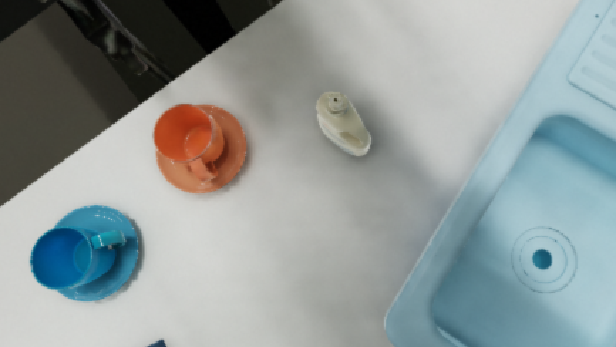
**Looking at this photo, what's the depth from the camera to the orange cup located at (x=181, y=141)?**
The orange cup located at (x=181, y=141) sits about 14.6 in away.

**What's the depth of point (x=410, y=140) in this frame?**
Maybe 13.3 in.

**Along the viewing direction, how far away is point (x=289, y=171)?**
That's 14.0 in.

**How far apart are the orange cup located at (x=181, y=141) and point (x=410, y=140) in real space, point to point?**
Roughly 9.7 in.

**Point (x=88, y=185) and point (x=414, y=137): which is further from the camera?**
Point (x=88, y=185) is more distant.

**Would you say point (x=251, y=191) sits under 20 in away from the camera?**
yes

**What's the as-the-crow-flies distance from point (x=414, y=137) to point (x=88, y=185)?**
It's about 14.1 in.

